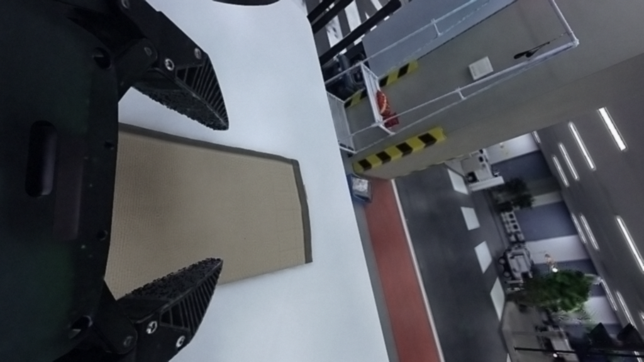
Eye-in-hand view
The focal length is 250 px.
- the point at x=261, y=63 vertical misalignment, end effector frame: 23.8 cm up.
- the point at x=127, y=127 along-axis offset from the jaw tips: 2.7 cm.
- the point at x=160, y=109 left/right of gripper: Left.
- the point at x=160, y=109 vertical displacement from fingertip boresight, wrist camera: 9.7 cm up.
- EE-frame vertical error the point at x=127, y=127: 6.5 cm up.
- fingertips to the point at x=160, y=109 along approach axis: 6.8 cm.
